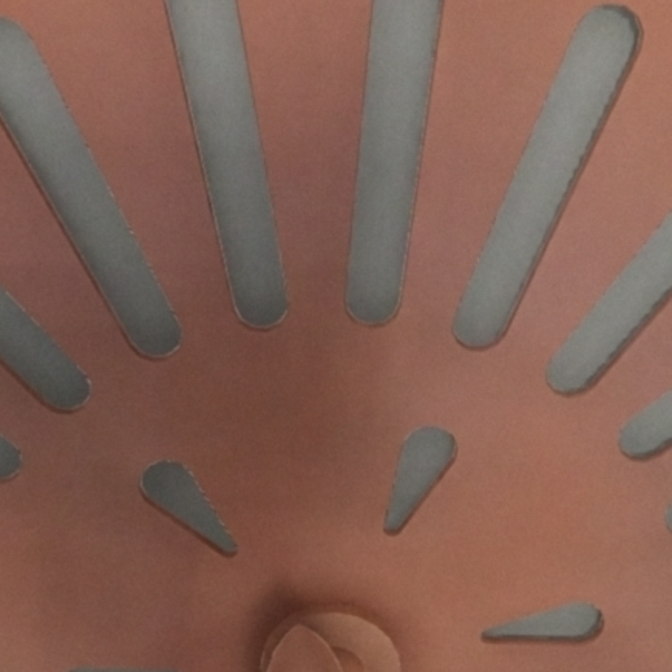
[request] Where along the depth axis is the surface at x=207, y=328, counting from the camera? Round it. Don't use digits.
[reply] twelve centimetres
[request] What's the camera's distance to the surface at x=481, y=408? Round it. Don't use digits.
[reply] thirteen centimetres
[request] please estimate depth for the surface at x=3, y=142
Round it. Don't use digits.
[reply] twelve centimetres
[request] Say the depth of the surface at x=593, y=507. Round it. Don't use digits.
[reply] thirteen centimetres
[request] What's the depth to the surface at x=606, y=400? Round it. Don't use digits.
[reply] thirteen centimetres
